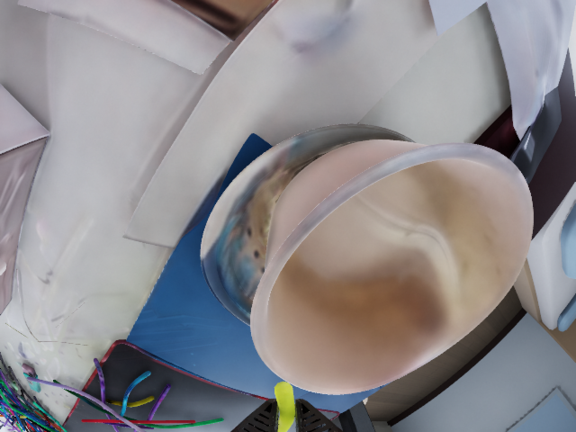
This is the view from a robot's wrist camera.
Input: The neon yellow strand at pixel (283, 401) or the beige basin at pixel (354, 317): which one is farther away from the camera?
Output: the beige basin
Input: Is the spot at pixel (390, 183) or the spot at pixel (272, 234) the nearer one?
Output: the spot at pixel (272, 234)
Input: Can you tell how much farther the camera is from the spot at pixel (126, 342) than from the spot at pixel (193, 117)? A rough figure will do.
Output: approx. 0.09 m
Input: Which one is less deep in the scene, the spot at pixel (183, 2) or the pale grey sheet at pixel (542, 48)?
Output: the spot at pixel (183, 2)
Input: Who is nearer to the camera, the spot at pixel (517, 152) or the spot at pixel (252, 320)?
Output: the spot at pixel (252, 320)
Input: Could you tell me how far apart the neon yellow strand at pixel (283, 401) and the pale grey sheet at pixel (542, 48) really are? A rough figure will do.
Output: approx. 0.35 m
